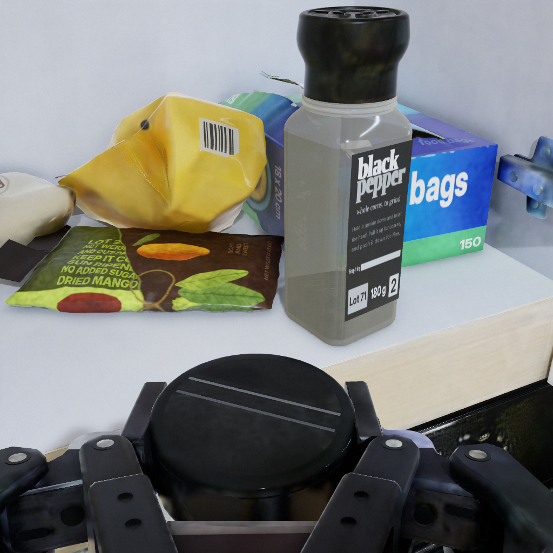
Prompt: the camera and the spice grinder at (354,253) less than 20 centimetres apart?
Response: No

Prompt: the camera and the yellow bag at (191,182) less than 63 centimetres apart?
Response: Yes

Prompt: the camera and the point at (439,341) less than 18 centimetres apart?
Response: No

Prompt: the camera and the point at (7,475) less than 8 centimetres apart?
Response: No

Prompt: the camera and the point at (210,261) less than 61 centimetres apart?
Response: Yes

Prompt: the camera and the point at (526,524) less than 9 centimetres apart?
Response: No

